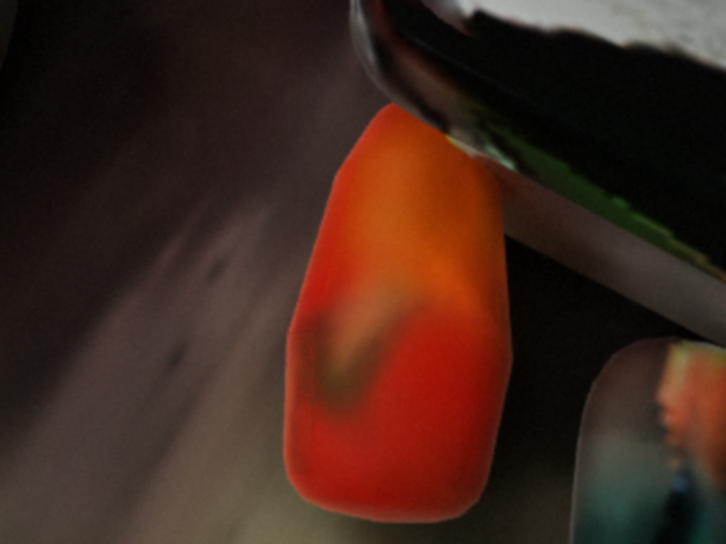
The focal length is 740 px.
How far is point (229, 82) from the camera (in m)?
0.17
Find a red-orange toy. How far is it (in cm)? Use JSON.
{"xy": [365, 423], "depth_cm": 10.1}
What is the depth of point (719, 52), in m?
0.09
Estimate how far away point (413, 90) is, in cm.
8.7
